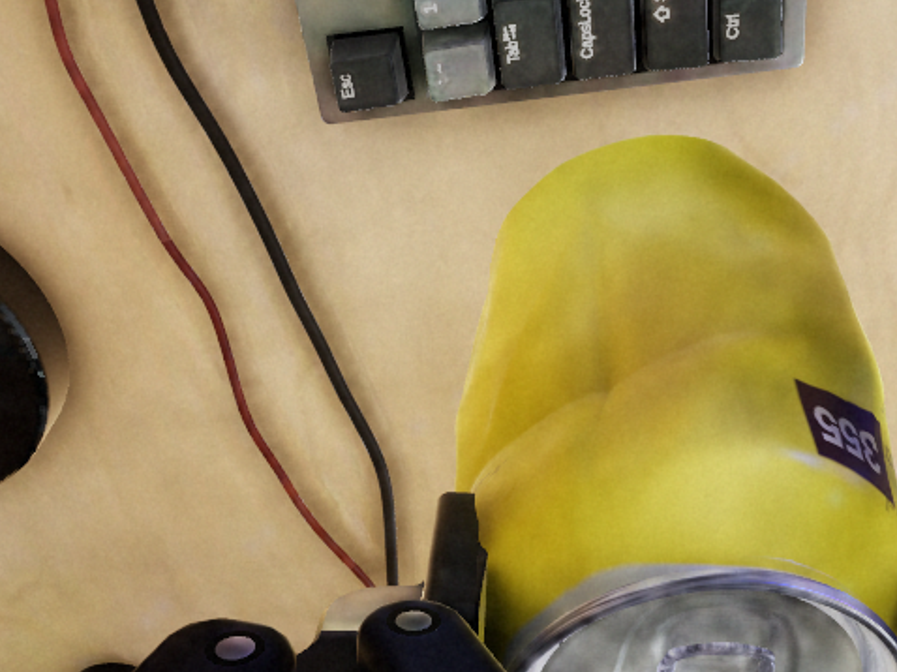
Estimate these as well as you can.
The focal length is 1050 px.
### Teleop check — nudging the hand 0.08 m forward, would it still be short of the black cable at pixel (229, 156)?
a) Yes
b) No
a

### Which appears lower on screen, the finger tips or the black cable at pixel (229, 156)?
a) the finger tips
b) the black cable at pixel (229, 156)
a

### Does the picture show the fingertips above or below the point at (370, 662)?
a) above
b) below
a

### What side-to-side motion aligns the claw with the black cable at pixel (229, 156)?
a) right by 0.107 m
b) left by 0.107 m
b

